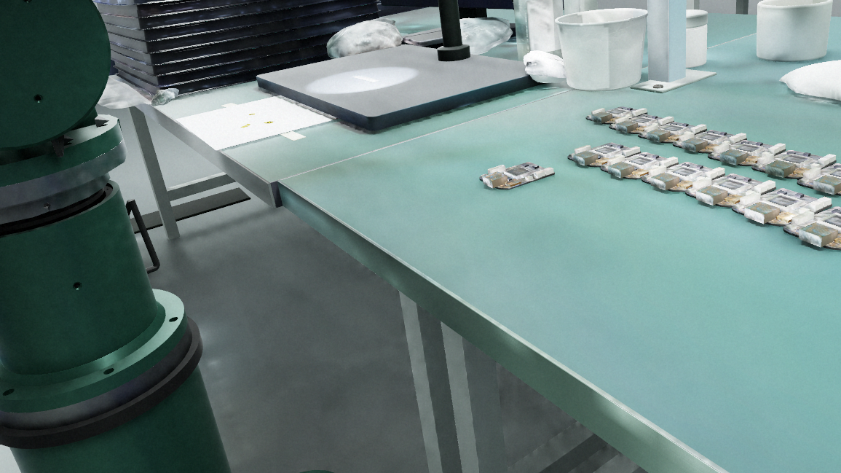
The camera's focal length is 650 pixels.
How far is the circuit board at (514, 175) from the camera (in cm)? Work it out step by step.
Physical span ≈ 6.0 cm
Edge pixels: (479, 180), (553, 171)
Span in the image = sqrt((553 - 479)^2 + (180 - 171)^2) = 75 px
Depth = focal length * physical span / span in the image = 650 * 6.0 / 75 = 52.0 cm
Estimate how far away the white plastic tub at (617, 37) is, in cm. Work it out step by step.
Physical span ≈ 9.4 cm
Edge pixels: (562, 53), (644, 45)
Span in the image = sqrt((644 - 562)^2 + (53 - 45)^2) = 82 px
Depth = focal length * physical span / span in the image = 650 * 9.4 / 82 = 74.5 cm
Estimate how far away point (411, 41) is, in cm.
112.8
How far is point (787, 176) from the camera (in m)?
0.471
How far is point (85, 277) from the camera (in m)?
0.418
